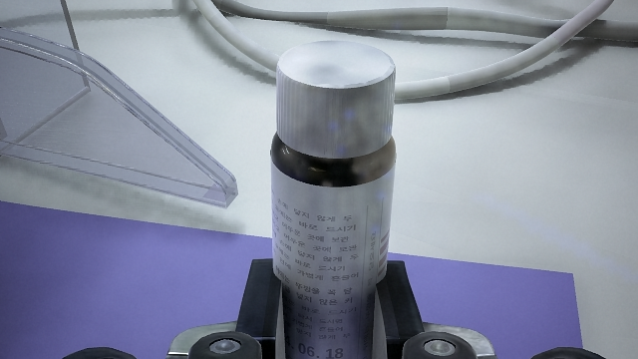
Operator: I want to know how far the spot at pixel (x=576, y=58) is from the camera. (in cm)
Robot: I'd estimate 35.0 centimetres.
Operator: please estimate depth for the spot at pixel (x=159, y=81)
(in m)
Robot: Roughly 0.327 metres.
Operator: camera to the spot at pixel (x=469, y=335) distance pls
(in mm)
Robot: Its depth is about 131 millimetres.
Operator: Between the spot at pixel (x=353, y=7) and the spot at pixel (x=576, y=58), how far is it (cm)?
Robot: Around 11.9 centimetres.
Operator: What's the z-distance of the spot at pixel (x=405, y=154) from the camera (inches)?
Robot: About 11.3 inches from the camera.
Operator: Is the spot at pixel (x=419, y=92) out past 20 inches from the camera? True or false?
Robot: false
